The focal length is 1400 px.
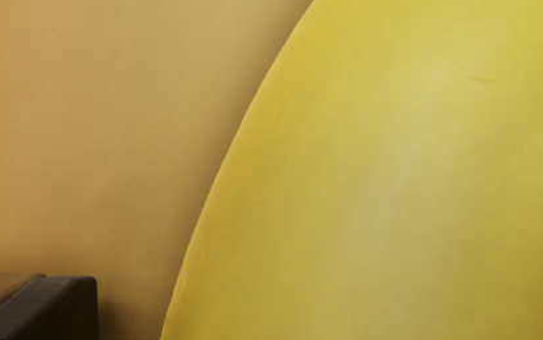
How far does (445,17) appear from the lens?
3.58 inches

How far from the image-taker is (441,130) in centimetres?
8.9

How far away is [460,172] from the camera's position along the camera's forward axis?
0.09 metres

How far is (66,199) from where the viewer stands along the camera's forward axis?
120mm

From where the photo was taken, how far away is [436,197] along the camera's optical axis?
0.292 ft

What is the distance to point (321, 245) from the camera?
0.296 feet

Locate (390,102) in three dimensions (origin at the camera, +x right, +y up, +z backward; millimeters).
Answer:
(8, 4, -90)

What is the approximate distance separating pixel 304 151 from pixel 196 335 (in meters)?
0.01

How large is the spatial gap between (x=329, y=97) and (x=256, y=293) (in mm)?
14

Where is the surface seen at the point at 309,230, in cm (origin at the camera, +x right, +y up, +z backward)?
(0.2, -0.4, -9.1)

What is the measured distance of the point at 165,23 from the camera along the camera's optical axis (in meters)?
0.12

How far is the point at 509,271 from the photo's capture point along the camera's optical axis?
0.09 meters

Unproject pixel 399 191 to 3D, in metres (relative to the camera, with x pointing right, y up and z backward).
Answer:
(0.008, -0.001, -0.089)

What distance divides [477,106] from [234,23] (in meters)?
0.03

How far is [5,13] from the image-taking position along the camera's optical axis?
117 mm

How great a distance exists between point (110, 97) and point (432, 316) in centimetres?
4.1
